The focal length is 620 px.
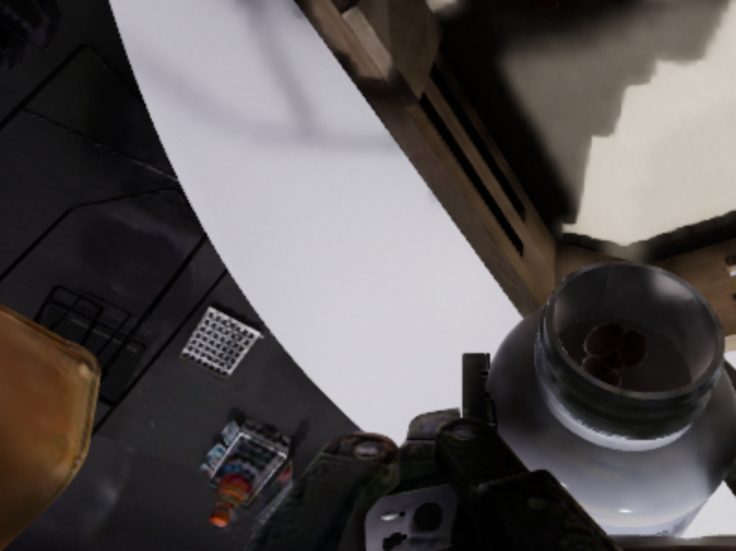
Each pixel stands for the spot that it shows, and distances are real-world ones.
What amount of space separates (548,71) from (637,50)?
0.030 m

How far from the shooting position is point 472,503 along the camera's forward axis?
0.100 m

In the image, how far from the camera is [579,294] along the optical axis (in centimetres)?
13.0

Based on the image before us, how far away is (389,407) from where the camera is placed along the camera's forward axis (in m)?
0.379

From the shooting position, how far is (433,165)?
185 millimetres

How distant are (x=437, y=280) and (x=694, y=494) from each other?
0.186m

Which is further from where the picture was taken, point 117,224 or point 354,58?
point 117,224

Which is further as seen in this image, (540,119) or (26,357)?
(26,357)

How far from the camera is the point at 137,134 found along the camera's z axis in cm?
166.8

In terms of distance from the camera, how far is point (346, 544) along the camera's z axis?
9.7 cm

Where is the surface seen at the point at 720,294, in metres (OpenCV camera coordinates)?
(0.133, 0.007, 0.217)

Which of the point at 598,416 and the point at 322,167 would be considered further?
the point at 322,167

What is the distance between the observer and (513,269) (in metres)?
0.207

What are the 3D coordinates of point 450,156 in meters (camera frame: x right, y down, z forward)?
(0.026, -0.037, 0.191)

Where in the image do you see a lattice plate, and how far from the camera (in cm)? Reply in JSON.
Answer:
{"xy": [237, 330], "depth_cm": 208.8}

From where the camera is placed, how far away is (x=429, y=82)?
0.195 meters

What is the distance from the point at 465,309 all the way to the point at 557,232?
69mm

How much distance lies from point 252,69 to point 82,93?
5.171ft
